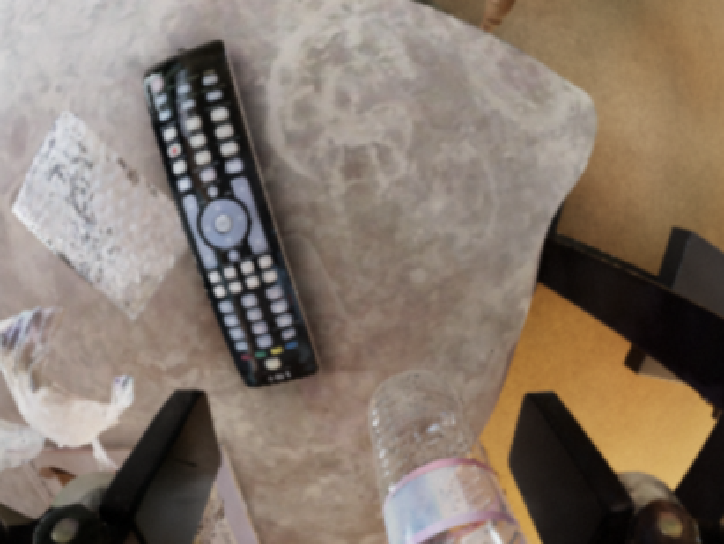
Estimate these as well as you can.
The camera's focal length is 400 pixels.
The plastic wrap at pixel (30,340) is at a depth of 18.7 cm.
The clear bubble wrap at pixel (120,261) is at a depth of 21.2 cm.
The surface at (383,95) is at a depth of 21.3 cm.
